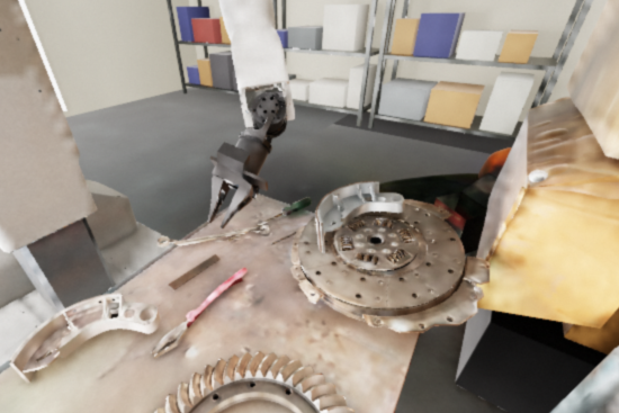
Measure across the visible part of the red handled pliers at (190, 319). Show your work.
Physical size ~ 22.0 cm
Edge pixels: (154, 356), (244, 267)
Size in pixels = sqrt((244 - 154)**2 + (356 - 267)**2) = 127 px
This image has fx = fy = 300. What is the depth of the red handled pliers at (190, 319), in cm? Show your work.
Distance from the camera = focal length * physical size / size in pixels = 300 * 22.0 / 127 = 52.0 cm
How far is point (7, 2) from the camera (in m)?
0.44
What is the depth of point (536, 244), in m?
0.53
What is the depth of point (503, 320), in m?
0.64
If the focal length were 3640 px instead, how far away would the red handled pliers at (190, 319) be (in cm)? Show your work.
Distance from the camera = focal length * physical size / size in pixels = 3640 * 22.0 / 127 = 630.6 cm
